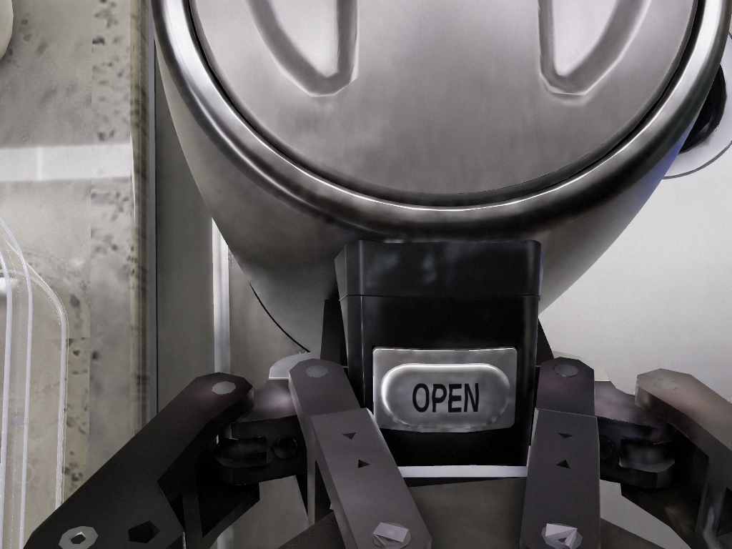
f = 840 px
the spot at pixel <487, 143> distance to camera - 16.2 cm.
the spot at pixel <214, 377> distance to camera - 17.4 cm.
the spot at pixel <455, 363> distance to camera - 16.7 cm.
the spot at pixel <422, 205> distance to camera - 16.7 cm.
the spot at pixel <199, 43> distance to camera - 17.4 cm.
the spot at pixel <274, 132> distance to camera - 16.6 cm.
